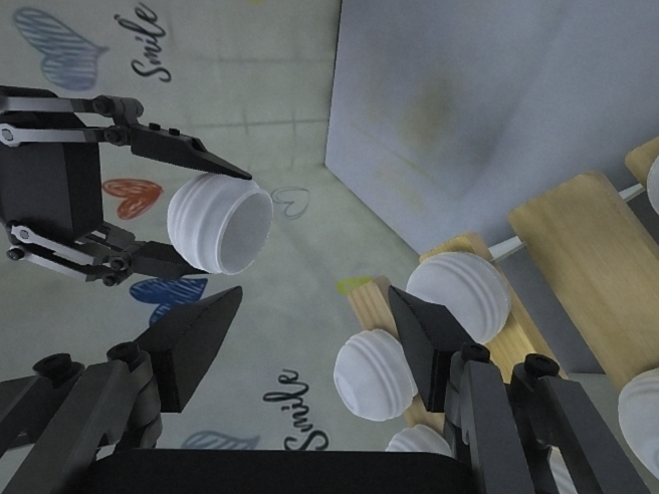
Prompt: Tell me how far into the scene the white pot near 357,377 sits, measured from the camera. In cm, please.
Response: 19 cm

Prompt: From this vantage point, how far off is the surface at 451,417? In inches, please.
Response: 3 in

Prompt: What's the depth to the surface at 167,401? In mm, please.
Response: 80 mm

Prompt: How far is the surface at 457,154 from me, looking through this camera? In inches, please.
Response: 13 in

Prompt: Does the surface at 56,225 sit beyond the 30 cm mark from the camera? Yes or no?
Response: no

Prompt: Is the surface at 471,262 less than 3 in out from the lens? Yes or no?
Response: no

